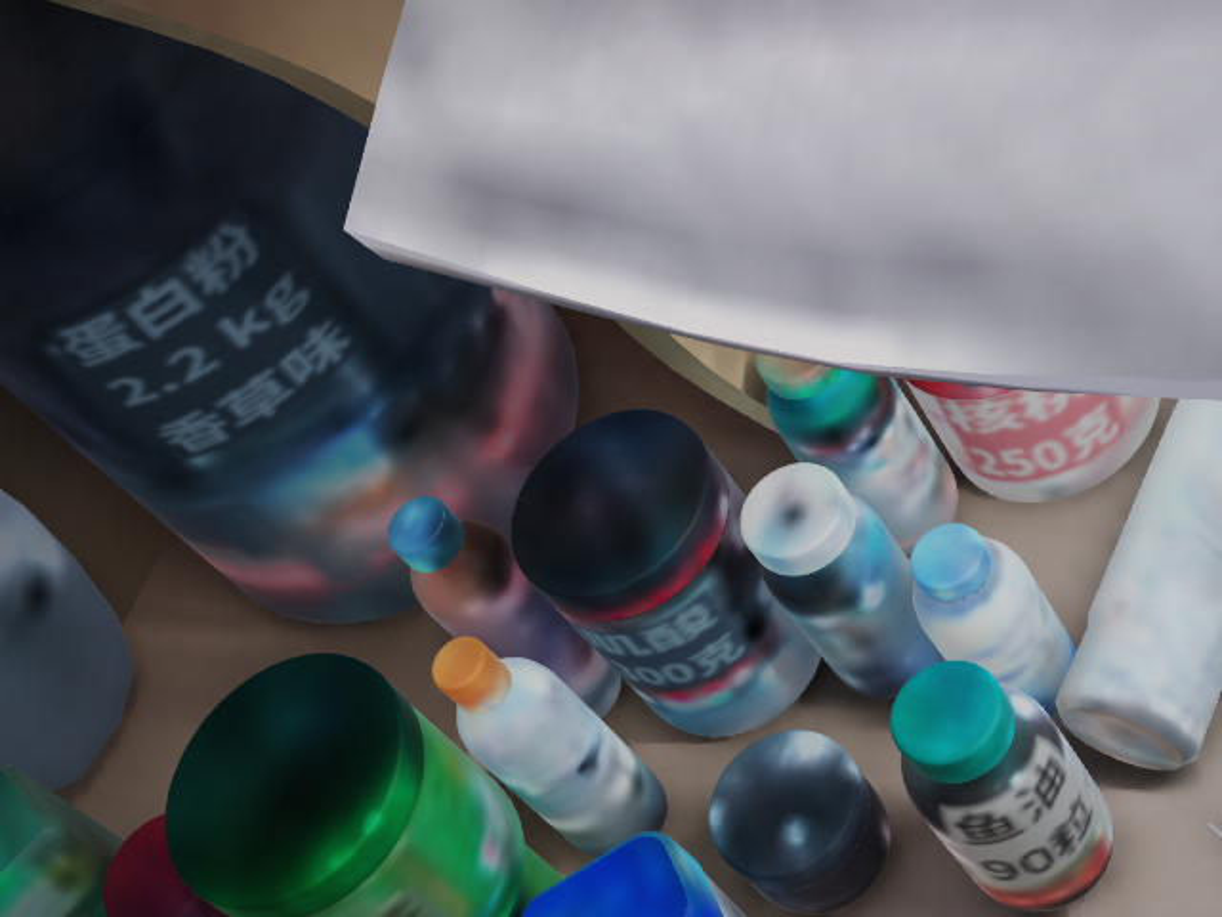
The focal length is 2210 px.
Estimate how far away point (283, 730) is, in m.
0.760
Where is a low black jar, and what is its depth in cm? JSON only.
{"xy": [799, 831], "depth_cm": 80.1}
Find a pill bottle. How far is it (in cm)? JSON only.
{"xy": [969, 778], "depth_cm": 72.0}
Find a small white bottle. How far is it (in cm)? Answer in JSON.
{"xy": [526, 707], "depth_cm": 80.9}
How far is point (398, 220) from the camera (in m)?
0.424
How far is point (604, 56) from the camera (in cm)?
40.9
